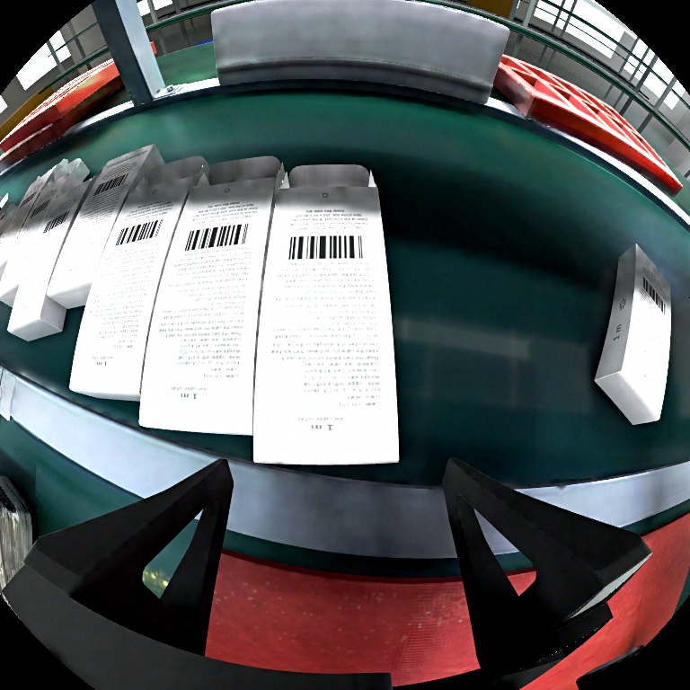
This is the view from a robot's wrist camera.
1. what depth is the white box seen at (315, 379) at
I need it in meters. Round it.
The depth is 0.13 meters.
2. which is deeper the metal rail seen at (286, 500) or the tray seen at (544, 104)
The tray lies farther out.
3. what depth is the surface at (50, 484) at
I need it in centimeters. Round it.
12 centimeters or so.
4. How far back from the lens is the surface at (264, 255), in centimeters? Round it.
15 centimeters.
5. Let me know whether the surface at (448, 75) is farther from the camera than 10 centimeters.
Yes
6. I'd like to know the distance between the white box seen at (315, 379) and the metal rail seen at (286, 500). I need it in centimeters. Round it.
I get 6 centimeters.
